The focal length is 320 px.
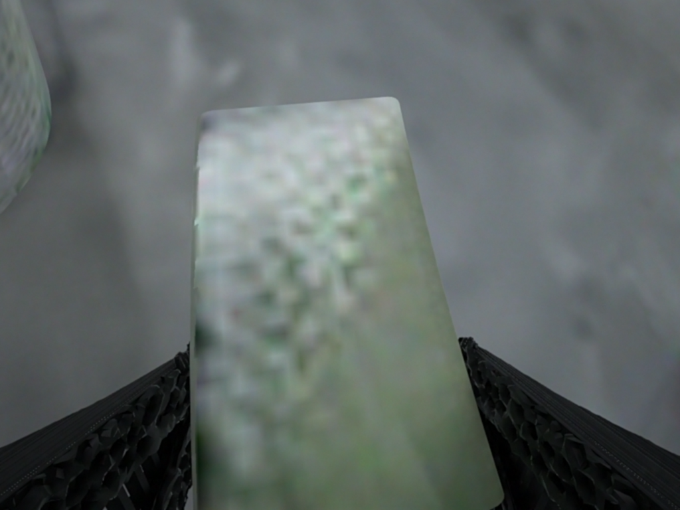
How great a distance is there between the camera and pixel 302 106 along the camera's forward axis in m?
0.092

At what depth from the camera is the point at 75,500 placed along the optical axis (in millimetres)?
47

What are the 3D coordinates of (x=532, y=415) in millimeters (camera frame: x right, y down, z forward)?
(36, 30, 60)

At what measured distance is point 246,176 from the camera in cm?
8.3

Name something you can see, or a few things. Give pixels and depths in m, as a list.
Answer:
- pale green rectangular block (350, 317): 0.075 m

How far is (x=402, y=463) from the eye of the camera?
66 mm

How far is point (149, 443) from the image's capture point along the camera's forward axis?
64 mm

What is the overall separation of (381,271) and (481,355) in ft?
0.113

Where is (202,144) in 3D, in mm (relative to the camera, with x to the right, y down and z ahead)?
(-37, -30, 85)

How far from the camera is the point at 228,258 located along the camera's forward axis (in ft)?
0.248

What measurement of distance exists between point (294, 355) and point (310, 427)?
0.049 ft

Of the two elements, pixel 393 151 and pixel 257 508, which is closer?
pixel 257 508

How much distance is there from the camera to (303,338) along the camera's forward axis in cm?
7.2

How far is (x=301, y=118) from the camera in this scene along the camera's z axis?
91 millimetres

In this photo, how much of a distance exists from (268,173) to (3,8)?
169 millimetres
